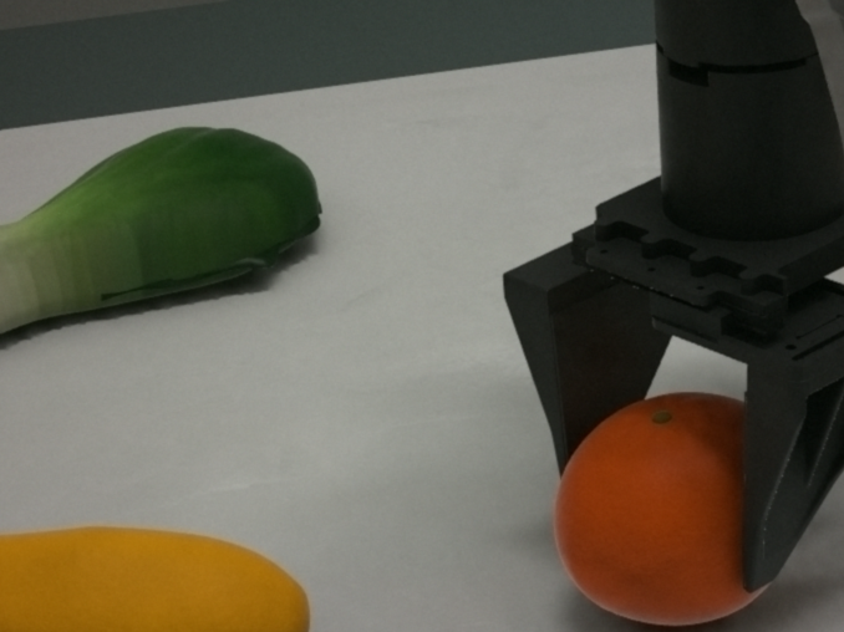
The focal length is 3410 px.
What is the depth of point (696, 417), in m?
1.04
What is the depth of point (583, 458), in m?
1.05
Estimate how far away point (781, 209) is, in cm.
100.9
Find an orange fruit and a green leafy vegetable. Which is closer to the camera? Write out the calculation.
Orange fruit: at (685, 530), depth ≈ 102.3 cm
Green leafy vegetable: at (187, 239), depth ≈ 127.8 cm
Compare the depths: 102.3 < 127.8
Closer to the camera: orange fruit
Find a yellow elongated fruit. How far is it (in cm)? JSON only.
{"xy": [118, 587], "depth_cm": 101.8}
